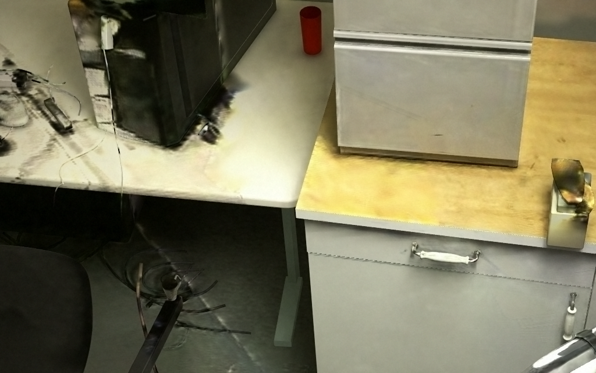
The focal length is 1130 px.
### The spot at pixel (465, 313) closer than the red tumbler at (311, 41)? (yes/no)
yes

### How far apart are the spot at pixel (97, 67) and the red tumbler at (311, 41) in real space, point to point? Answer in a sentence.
Going straight from the spot at pixel (97, 67) to the red tumbler at (311, 41) covers 1.9 feet.

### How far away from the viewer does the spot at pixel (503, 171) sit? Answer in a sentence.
The depth of the spot at pixel (503, 171) is 7.8 feet.

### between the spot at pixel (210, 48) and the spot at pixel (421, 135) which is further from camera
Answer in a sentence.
Between the spot at pixel (210, 48) and the spot at pixel (421, 135), the more distant from the lens is the spot at pixel (210, 48).

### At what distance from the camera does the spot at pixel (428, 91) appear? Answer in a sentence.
In this image, the depth of the spot at pixel (428, 91) is roughly 7.4 feet.

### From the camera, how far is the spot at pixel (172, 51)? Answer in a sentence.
The spot at pixel (172, 51) appears at a camera distance of 8.6 feet.

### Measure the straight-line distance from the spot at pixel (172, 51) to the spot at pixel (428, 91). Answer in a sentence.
Going straight from the spot at pixel (172, 51) to the spot at pixel (428, 91) covers 2.2 feet.

